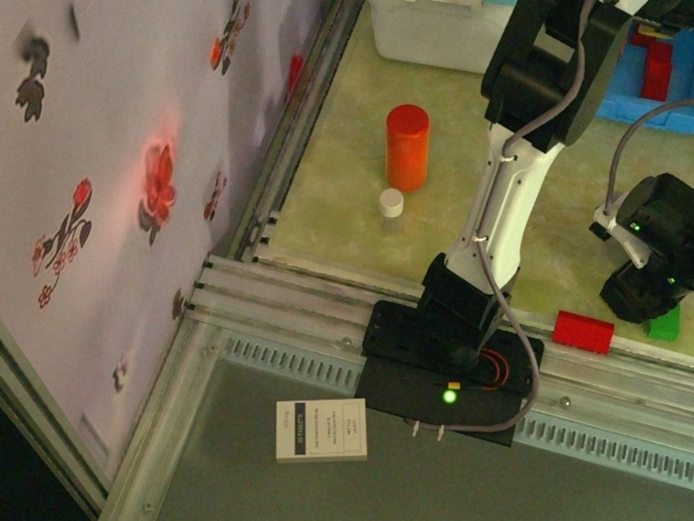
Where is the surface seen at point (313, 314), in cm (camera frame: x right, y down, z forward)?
(-4.0, 6.4, 123.0)

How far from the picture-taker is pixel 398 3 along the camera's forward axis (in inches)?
51.22

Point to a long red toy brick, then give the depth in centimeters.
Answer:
[660,84], 133.4 centimeters

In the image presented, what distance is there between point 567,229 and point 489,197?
341 millimetres

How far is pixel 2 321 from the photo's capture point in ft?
2.610

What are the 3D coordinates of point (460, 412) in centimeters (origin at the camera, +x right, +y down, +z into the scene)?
(12.5, 16.8, 114.2)

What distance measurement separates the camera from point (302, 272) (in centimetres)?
128.0

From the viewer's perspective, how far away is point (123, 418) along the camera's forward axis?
1119 millimetres

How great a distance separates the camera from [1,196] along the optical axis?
75.7 centimetres

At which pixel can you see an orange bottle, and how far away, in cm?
[407, 165], 125.2 cm

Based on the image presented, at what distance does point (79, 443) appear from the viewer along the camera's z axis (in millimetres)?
1006

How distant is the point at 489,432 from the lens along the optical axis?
1129 mm

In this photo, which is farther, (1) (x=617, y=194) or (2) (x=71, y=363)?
(1) (x=617, y=194)

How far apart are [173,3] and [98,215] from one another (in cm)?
21.6

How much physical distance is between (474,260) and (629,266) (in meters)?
0.176

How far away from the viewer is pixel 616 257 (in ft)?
4.094

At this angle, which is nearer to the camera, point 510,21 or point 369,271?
point 510,21

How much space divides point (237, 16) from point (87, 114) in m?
0.351

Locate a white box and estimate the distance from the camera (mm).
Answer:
(316, 438), 1120 mm
